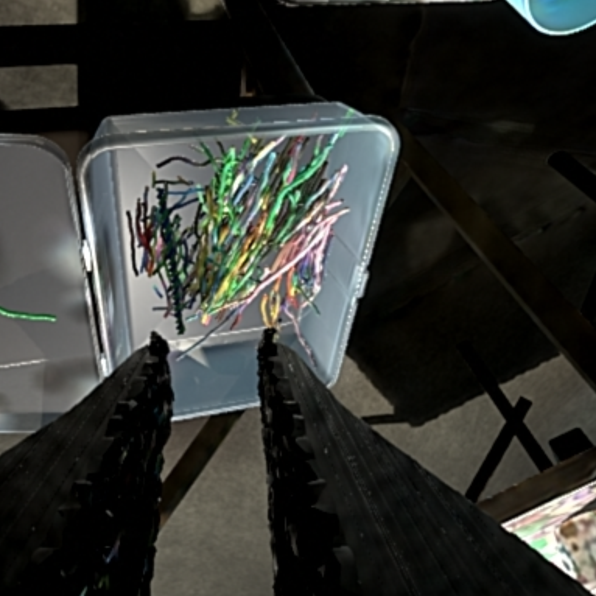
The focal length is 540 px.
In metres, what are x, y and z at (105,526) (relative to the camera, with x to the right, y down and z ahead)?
(-0.021, 0.024, 0.061)

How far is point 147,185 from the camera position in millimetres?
357

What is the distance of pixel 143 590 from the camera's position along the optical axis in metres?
0.087

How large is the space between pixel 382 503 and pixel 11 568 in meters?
0.032

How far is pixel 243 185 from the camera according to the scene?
1.214 ft

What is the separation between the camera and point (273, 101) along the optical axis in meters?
0.363

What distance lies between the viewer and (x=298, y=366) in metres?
0.091

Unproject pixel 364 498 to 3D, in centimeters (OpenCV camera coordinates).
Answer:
(0.6, 1.8, 5.7)

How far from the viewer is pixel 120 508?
69 mm

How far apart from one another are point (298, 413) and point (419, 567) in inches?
1.05

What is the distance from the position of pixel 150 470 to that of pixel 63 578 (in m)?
0.046

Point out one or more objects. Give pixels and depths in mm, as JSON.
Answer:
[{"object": "patterned cup", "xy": [579, 537], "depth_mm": 529}]

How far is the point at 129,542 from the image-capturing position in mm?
88

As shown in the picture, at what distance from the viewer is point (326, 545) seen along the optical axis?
53 mm

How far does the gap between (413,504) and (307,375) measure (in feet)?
0.110
